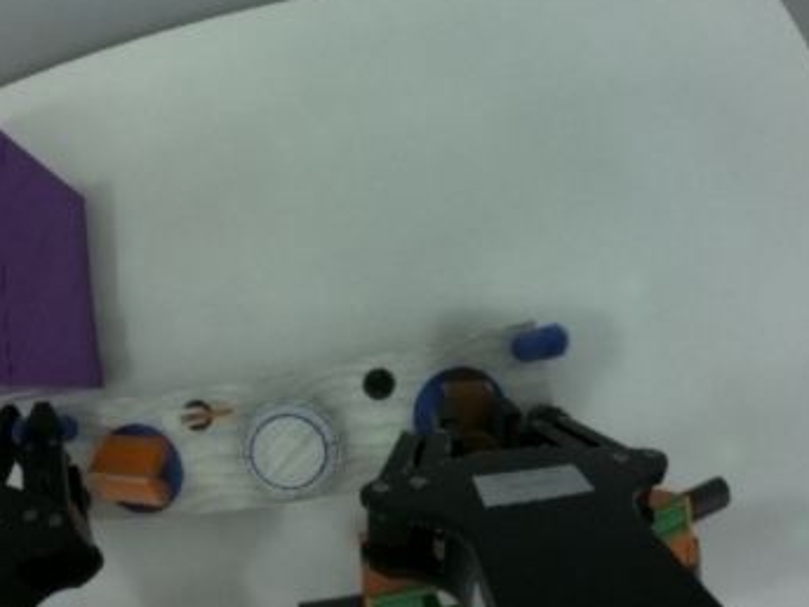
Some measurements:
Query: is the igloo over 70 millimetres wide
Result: No.
